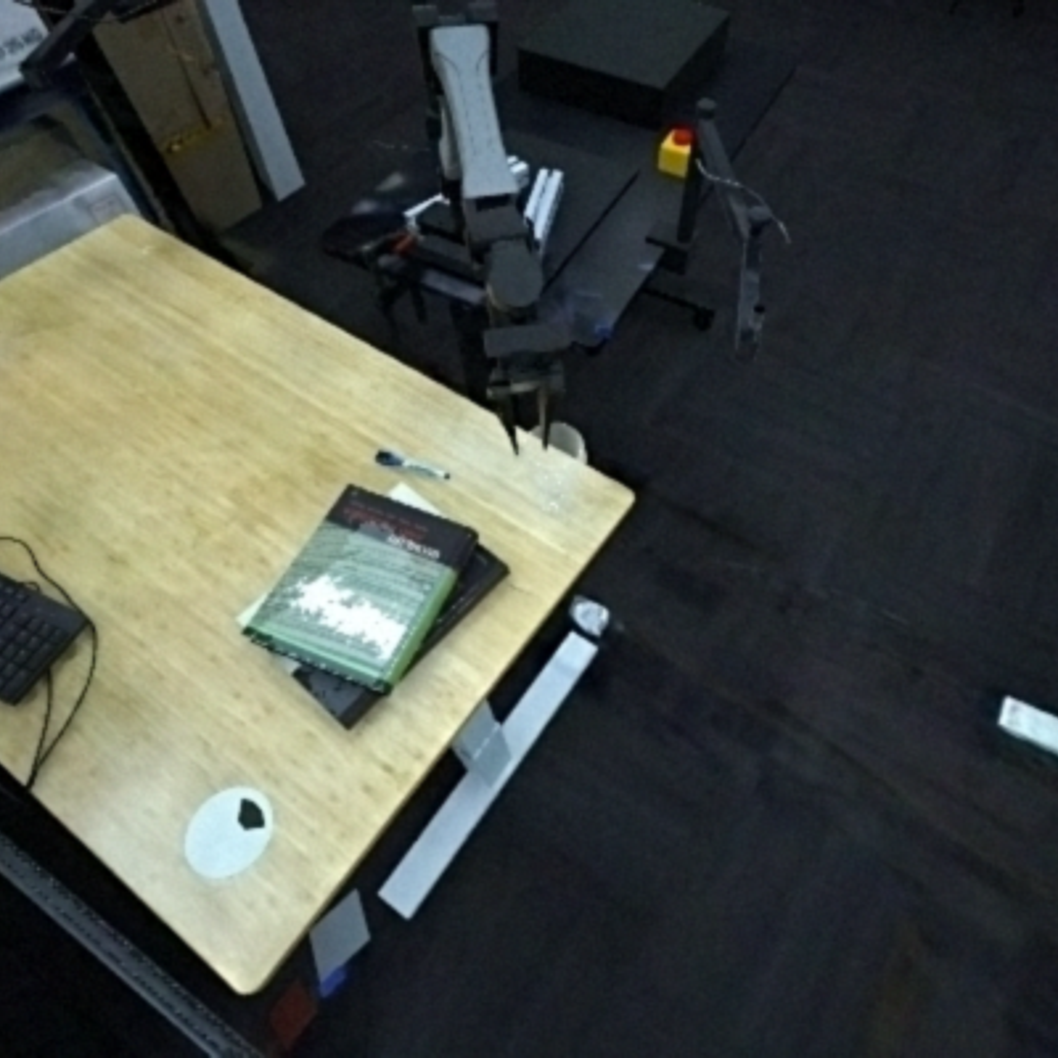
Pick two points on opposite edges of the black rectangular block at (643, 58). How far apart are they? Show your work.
Actual size ≈ 40.4 cm
Opposite edges: (537, 29), (705, 75)
Size in pixels = sqrt((705 - 537)^2 + (75 - 29)^2) = 174 px
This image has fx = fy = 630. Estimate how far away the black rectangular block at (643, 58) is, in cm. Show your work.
Distance from the camera = focal length * actual size / size in pixels = 630 * 40.4 / 174 = 146.3 cm
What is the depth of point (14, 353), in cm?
107.2
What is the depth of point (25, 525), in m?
0.91
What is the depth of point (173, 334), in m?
1.11
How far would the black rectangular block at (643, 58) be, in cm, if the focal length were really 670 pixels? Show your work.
Distance from the camera = focal length * actual size / size in pixels = 670 * 40.4 / 174 = 155.6 cm
